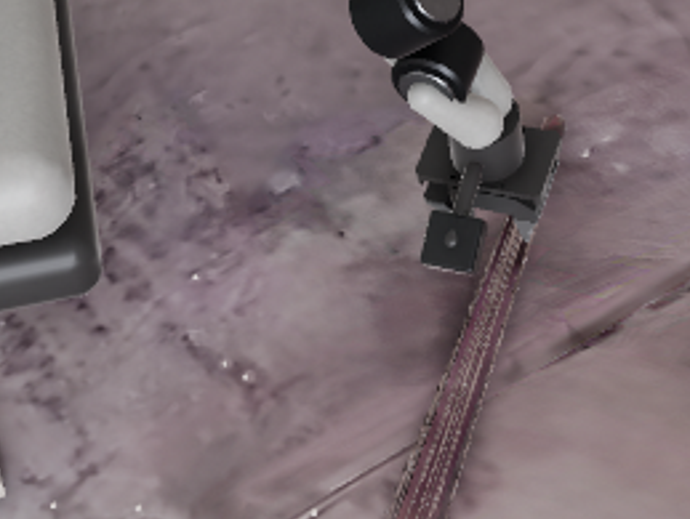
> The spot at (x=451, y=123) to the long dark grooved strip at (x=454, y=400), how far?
0.9 ft.
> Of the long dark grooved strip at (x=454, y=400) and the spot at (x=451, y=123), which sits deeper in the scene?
The long dark grooved strip at (x=454, y=400).
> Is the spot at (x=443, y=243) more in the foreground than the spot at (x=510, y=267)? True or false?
True.
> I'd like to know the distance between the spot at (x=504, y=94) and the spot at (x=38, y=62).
1.4 ft.
